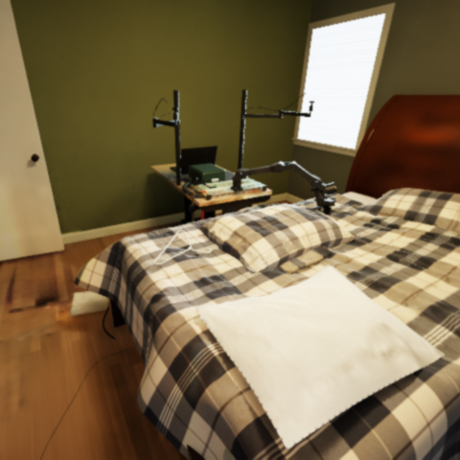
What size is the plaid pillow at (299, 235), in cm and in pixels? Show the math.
Physical size ≈ 65.9 cm
Edge pixels: (225, 252), (342, 226)
Size in the image = √((342 − 225)² + (252 − 226)²) = 120 px
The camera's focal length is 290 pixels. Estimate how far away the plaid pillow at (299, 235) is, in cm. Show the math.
Depth = focal length × physical size ÷ size in the image = 290 × 65.9 ÷ 120 = 159.3 cm
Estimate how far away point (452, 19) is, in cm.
215.8
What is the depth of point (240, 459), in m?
0.725
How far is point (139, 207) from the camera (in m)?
3.187
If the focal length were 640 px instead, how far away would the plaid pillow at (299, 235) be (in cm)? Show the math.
Depth = focal length × physical size ÷ size in the image = 640 × 65.9 ÷ 120 = 351.5 cm
